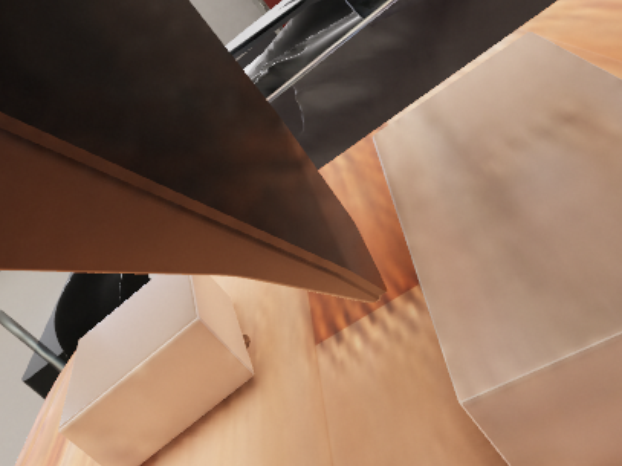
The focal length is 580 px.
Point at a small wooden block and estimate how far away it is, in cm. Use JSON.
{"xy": [116, 401], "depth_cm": 9.0}
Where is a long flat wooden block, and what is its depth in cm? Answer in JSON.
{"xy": [524, 179], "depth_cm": 5.9}
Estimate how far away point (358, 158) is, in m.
0.131
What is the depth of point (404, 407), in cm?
6.7
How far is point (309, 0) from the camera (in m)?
0.314
